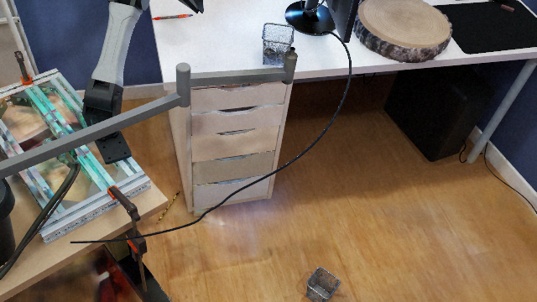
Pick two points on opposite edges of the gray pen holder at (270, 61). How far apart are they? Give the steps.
True size ≈ 13.8 cm
Edge pixels: (274, 67), (279, 23)
Apparent size = √((279 − 274)² + (67 − 23)²) = 44 px
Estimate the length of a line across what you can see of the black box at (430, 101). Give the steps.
True size ≈ 44.5 cm
Edge pixels: (394, 79), (473, 128)
Apparent size = √((473 − 394)² + (128 − 79)²) = 93 px
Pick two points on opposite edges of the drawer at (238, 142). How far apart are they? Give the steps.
True size ≈ 32.1 cm
Edge pixels: (191, 148), (276, 139)
Apparent size = √((276 − 191)² + (148 − 139)²) = 85 px
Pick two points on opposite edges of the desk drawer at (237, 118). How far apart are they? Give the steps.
True size ≈ 32.3 cm
Edge pixels: (191, 124), (282, 114)
Apparent size = √((282 − 191)² + (124 − 114)²) = 92 px
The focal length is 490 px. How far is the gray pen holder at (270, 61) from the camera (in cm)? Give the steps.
Depth = focal length × true size ÷ apparent size = 490 × 13.8 ÷ 44 = 153.7 cm
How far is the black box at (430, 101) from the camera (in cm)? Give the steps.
Depth = focal length × true size ÷ apparent size = 490 × 44.5 ÷ 93 = 234.5 cm
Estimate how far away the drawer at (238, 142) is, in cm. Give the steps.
Depth = focal length × true size ÷ apparent size = 490 × 32.1 ÷ 85 = 185.0 cm
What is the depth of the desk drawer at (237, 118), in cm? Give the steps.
Depth = focal length × true size ÷ apparent size = 490 × 32.3 ÷ 92 = 172.0 cm
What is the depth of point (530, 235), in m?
2.174
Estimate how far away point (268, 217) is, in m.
2.080
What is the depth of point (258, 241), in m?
1.998
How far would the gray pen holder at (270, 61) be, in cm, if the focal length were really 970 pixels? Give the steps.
Depth = focal length × true size ÷ apparent size = 970 × 13.8 ÷ 44 = 304.2 cm
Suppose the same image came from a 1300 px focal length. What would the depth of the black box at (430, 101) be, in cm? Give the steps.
Depth = focal length × true size ÷ apparent size = 1300 × 44.5 ÷ 93 = 622.0 cm
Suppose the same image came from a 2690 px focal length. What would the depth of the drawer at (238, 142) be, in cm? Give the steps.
Depth = focal length × true size ÷ apparent size = 2690 × 32.1 ÷ 85 = 1015.9 cm
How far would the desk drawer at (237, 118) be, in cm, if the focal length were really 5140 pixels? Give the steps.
Depth = focal length × true size ÷ apparent size = 5140 × 32.3 ÷ 92 = 1804.6 cm
